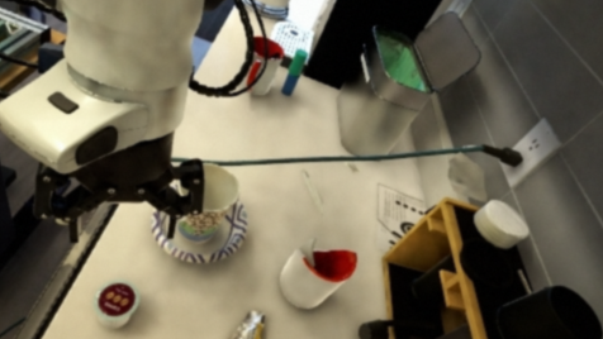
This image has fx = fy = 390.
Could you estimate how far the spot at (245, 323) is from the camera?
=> 56.3 cm.
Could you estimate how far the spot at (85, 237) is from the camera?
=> 62.4 cm.
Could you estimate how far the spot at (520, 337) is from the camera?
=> 44.9 cm.
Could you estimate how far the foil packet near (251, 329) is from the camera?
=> 54.9 cm.
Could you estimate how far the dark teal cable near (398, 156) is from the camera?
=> 66.7 cm.
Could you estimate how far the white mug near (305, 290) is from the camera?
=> 57.3 cm.
